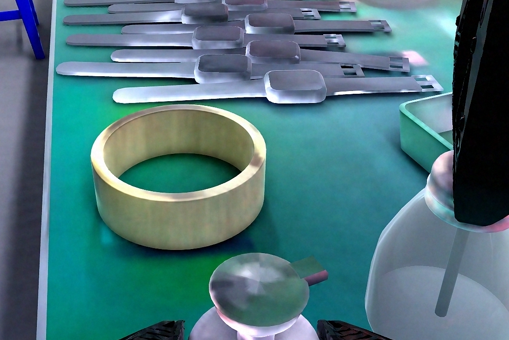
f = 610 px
With a tolerance of 2 centimeters, is the gripper pointed at the tape ring at (149, 132)? True or false? Answer: False.
Would the tape ring at (149, 132) remain out ahead of the end effector after it moves 14 centimeters forward? True or false? Answer: True.
